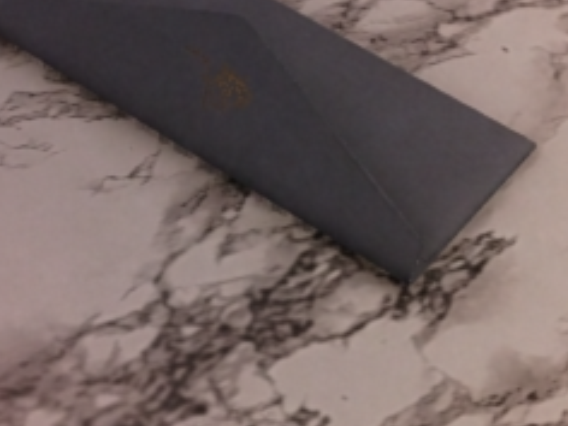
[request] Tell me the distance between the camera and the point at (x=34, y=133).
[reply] 20.3 inches.
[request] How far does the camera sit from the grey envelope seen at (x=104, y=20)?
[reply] 20.7 inches.
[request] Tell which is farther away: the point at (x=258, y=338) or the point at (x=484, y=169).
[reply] The point at (x=484, y=169).
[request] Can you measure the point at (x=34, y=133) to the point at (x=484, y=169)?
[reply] 7.3 inches.
